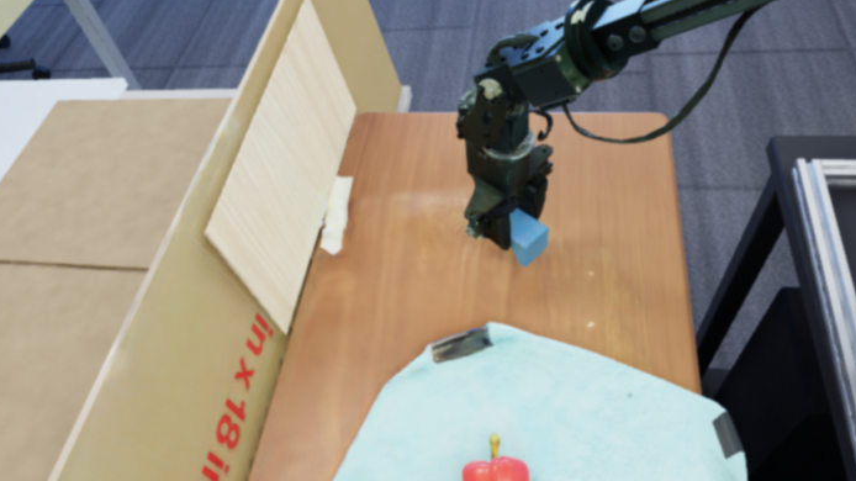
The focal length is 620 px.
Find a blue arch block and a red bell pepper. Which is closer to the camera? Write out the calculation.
Blue arch block: at (526, 241), depth ≈ 53.1 cm
Red bell pepper: at (505, 477), depth ≈ 42.1 cm
Depths: 42.1 < 53.1
Answer: red bell pepper
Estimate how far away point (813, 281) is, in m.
0.55
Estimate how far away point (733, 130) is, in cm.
154.9
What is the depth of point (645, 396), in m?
0.49
